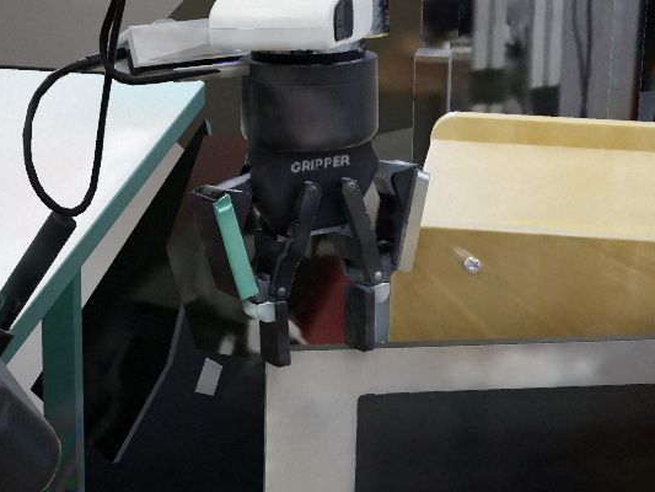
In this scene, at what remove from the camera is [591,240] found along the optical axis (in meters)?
1.241

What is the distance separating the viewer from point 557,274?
4.104 feet

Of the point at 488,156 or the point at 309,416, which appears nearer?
the point at 309,416

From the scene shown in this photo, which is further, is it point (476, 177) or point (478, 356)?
point (476, 177)

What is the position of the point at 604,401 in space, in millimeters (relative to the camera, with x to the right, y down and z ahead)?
(166, 93, 1225)

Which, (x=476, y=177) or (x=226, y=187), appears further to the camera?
(x=476, y=177)

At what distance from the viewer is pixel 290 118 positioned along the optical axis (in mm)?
1081

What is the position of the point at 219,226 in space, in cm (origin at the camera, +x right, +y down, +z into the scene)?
(-5.7, -1.0, 108.3)

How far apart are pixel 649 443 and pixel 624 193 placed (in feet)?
0.720

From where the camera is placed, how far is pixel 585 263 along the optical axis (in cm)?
124.6

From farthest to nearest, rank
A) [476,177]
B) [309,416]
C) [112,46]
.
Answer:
[476,177] → [309,416] → [112,46]

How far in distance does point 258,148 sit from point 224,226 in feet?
0.156

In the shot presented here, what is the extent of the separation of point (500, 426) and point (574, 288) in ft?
0.327

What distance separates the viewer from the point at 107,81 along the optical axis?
107.5 cm

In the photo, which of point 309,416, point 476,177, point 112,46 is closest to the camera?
point 112,46

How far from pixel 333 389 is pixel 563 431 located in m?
0.144

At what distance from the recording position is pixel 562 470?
4.055 ft

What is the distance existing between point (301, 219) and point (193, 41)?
120mm

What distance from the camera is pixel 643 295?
4.092 ft

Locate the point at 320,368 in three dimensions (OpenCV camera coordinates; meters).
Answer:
(-0.004, 0.071, 1.193)

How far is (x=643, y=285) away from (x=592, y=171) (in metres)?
0.211

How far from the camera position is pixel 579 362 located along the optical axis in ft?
3.989

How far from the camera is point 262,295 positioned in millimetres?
1108
